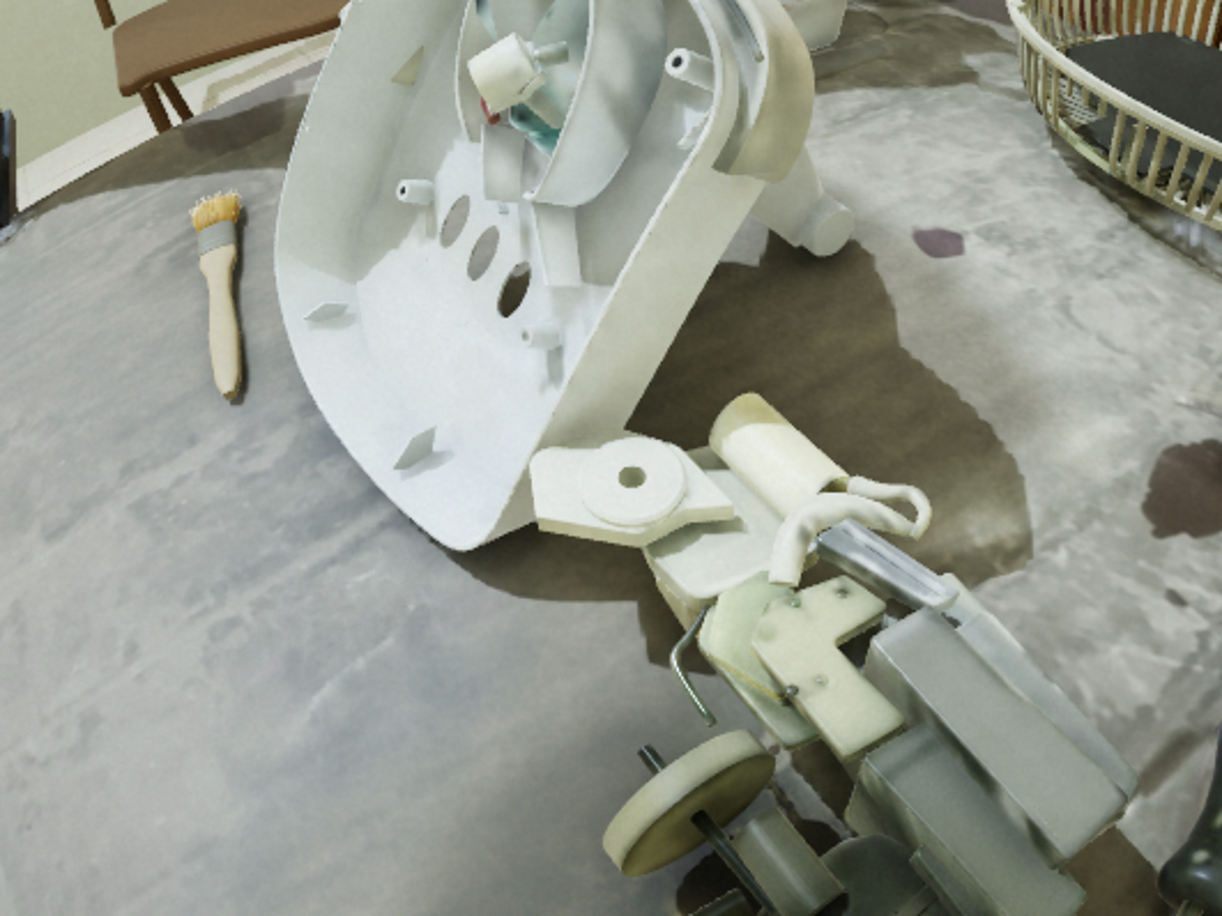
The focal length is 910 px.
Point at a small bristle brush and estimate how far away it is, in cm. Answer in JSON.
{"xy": [210, 233], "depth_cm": 34.8}
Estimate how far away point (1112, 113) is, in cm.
37.9
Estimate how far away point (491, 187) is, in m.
0.25
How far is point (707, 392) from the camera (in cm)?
30.1
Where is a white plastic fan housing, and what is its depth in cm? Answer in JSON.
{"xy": [617, 63], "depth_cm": 21.1}
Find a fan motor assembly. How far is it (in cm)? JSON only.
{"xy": [990, 880], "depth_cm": 15.4}
